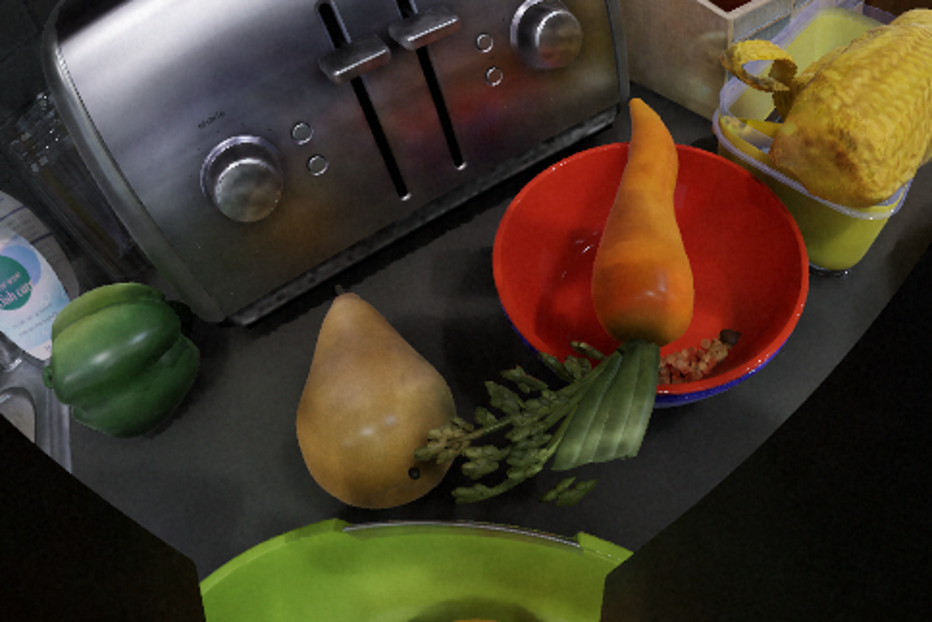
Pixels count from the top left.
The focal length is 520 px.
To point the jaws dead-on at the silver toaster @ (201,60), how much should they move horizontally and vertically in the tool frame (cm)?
9.5 to the left, then 14.1 up
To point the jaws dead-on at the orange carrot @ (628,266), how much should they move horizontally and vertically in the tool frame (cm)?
7.1 to the right, then 5.4 up
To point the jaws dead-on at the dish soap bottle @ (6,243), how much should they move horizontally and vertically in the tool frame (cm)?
26.2 to the left, then 7.1 up
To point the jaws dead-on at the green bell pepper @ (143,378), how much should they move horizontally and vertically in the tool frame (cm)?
14.6 to the left, then 0.0 up
